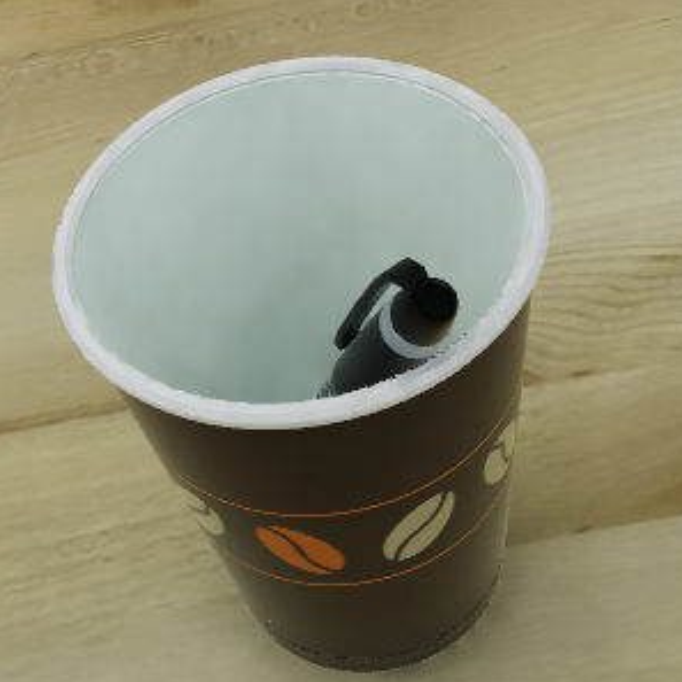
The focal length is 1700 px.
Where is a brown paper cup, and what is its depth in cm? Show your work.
Location: (150, 258)
Edges: (198, 85), (504, 552)
Size in the image = √((504 − 198)² + (552 − 85)²) = 558 px
Physical size ≈ 11.2 cm
Distance from the camera = focal length × physical size ÷ size in the image = 1700 × 11.2 ÷ 558 = 34.1 cm
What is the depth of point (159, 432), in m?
0.299
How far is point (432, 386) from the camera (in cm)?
27.9
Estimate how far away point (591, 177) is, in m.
0.447
